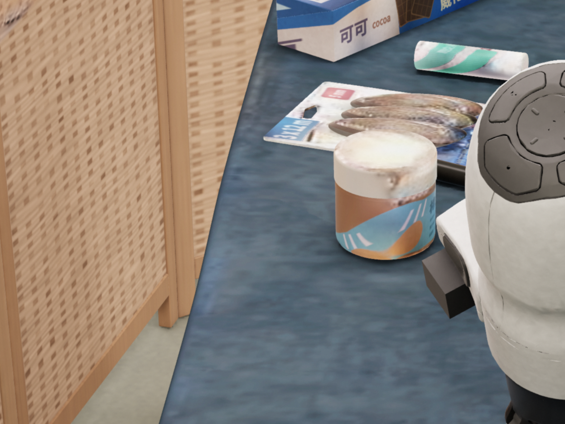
[INFO] the spot at pixel (x=224, y=241) distance from lens: 1.65 m
[INFO] the spot at pixel (x=270, y=180) distance from lens: 1.74 m
[INFO] the brown jar seen at (x=384, y=233) distance from lens: 1.61 m
[INFO] the spot at pixel (x=12, y=216) distance from lens: 2.47 m
[INFO] the spot at pixel (x=53, y=306) distance from lens: 2.61 m
